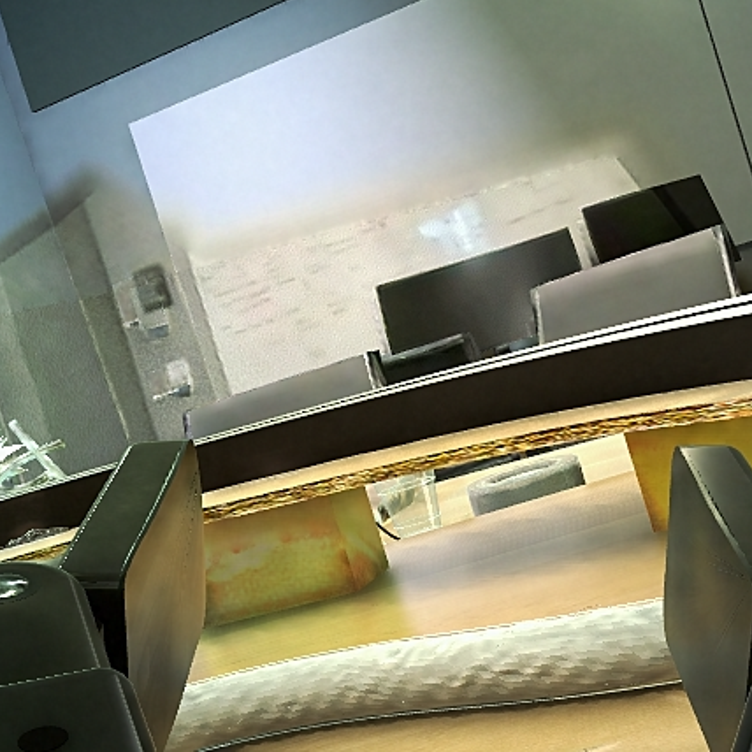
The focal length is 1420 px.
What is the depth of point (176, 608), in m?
0.138
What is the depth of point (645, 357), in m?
0.444
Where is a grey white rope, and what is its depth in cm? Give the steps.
Position in the image: (545, 654)
Edge pixels: (410, 638), (422, 713)
Apparent size = sqrt((422 - 410)^2 + (713 - 638)^2) = 76 px
Real size ≈ 1.8 cm
Depth = focal length * real size / apparent size = 1420 * 1.8 / 76 = 33.6 cm
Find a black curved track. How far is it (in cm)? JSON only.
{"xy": [744, 347], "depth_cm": 41.4}
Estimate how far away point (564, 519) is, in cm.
56.4
